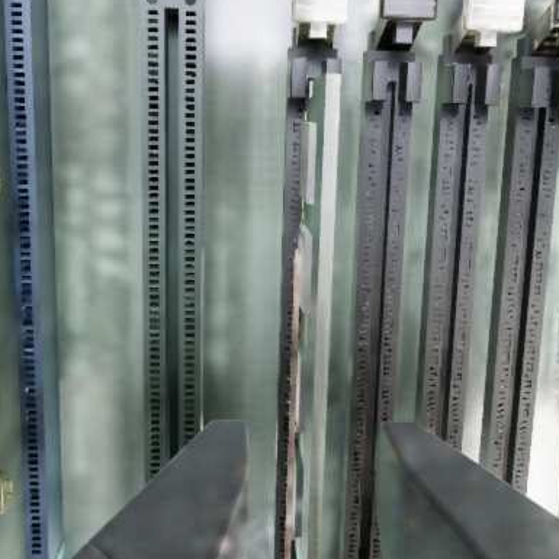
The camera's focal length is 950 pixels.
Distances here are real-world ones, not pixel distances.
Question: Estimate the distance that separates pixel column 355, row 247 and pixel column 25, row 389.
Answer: Approximately 4.9 cm

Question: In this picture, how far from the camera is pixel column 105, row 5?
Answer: Approximately 12.8 cm

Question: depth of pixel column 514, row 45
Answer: Approximately 13.1 cm

